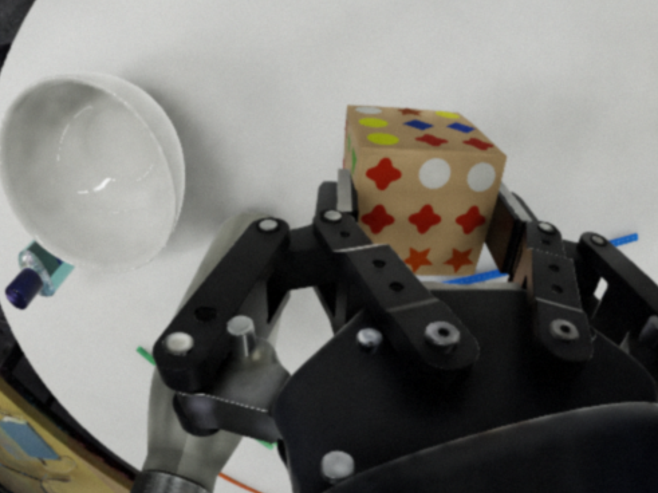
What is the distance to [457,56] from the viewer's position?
0.876ft

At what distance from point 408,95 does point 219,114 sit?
0.143m

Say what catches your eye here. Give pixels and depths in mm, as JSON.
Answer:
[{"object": "bowl", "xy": [115, 188], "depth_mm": 321}]

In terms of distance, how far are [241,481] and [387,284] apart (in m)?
0.713

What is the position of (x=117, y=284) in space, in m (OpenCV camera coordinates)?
(-0.223, 0.043, 0.397)

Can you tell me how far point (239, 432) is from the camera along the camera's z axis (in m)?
0.082

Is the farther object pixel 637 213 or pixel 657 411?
pixel 637 213

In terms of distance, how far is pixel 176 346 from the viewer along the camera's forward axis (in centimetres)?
7.6

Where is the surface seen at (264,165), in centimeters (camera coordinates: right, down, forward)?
(-5.1, -6.4, 32.0)

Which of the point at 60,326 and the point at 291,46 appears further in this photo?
the point at 60,326

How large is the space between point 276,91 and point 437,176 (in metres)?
0.189

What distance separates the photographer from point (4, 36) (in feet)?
2.850

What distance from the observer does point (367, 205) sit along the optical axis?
144 mm

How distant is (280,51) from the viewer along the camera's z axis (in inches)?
10.63

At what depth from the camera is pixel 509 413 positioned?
67 mm

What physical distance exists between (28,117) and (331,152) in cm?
23.7

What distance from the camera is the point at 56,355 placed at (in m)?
0.481

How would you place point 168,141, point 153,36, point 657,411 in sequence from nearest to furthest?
point 657,411 < point 168,141 < point 153,36
